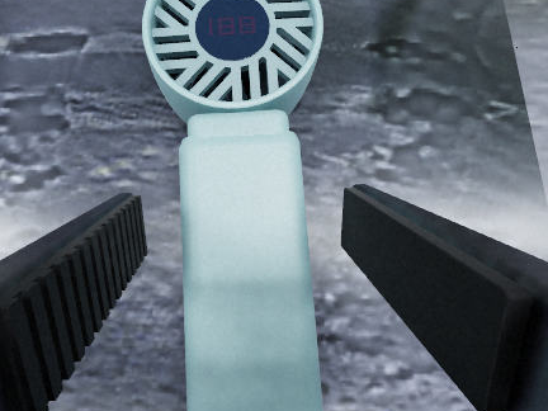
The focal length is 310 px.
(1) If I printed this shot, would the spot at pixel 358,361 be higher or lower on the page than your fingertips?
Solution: lower
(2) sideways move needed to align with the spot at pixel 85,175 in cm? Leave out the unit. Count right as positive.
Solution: -7
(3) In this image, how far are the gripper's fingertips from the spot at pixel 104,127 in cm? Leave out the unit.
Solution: 8
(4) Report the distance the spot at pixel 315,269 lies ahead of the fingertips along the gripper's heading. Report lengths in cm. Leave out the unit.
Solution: 1
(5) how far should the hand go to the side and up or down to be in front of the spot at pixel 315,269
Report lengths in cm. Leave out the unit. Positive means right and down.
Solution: (3, 3)
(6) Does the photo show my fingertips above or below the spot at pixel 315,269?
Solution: above
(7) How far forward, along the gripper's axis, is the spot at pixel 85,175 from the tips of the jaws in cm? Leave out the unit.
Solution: 3
